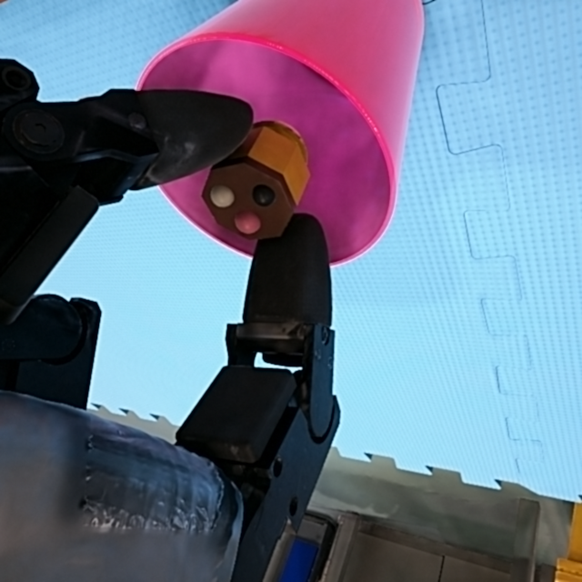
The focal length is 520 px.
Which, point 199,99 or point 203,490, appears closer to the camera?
point 203,490

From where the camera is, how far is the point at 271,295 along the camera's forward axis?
131mm

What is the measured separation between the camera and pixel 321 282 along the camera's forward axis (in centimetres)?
13.3

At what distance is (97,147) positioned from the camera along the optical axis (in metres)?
0.091

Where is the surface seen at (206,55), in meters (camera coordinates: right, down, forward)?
(-0.025, -0.069, 0.152)

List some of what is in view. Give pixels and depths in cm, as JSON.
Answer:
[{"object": "octagonal block", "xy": [265, 157], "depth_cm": 12.5}]

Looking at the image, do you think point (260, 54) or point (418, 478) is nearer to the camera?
point (260, 54)

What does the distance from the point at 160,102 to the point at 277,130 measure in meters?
0.043

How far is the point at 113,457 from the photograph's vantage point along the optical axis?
68 millimetres

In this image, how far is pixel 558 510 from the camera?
4.235ft

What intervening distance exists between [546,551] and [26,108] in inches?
72.73

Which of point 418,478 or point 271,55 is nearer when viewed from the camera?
point 271,55

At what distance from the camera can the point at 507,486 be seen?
1.293 metres

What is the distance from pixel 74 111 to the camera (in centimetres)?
9.0

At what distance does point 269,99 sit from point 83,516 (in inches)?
6.25

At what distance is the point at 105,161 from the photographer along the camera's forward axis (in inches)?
4.11

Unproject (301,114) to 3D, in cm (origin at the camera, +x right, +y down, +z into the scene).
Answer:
(0.4, -6.6, 19.3)

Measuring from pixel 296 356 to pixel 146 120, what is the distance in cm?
7.3
